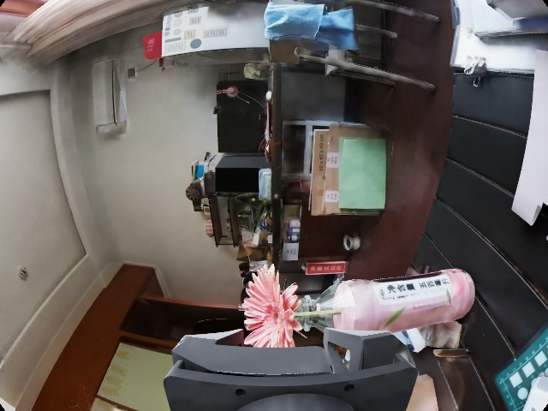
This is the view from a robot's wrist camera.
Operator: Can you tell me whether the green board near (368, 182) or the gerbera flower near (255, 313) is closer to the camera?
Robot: the gerbera flower
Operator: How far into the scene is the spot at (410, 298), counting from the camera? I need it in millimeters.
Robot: about 180 millimeters
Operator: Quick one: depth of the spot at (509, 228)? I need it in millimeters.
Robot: about 143 millimeters
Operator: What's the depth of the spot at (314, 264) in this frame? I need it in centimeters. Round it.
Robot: about 201 centimeters
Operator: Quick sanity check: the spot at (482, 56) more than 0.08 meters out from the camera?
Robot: yes
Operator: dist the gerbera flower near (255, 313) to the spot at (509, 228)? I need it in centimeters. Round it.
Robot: about 27 centimeters
